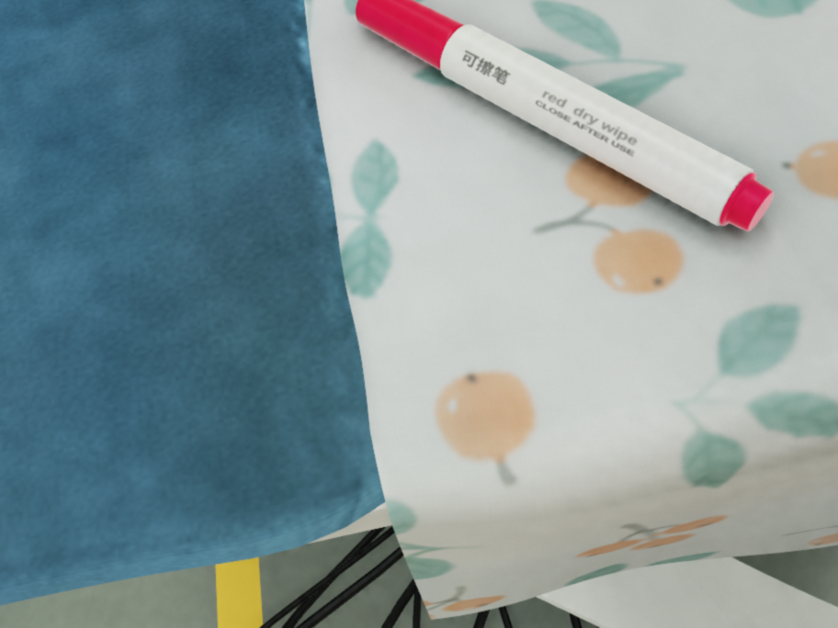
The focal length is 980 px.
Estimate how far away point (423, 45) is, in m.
0.30
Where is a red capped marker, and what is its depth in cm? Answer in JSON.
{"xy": [667, 165], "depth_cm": 26.1}
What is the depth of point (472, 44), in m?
0.29
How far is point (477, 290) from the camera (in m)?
0.27
